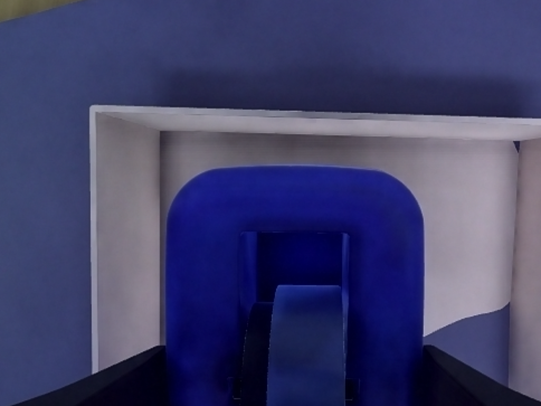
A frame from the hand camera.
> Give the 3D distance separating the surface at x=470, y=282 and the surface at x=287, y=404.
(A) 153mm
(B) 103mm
A
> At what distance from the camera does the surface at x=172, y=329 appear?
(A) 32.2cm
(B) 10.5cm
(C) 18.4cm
B
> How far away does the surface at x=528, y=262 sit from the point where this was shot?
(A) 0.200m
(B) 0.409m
A
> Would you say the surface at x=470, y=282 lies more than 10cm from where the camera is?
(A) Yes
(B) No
A
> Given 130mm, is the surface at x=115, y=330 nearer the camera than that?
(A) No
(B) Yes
A
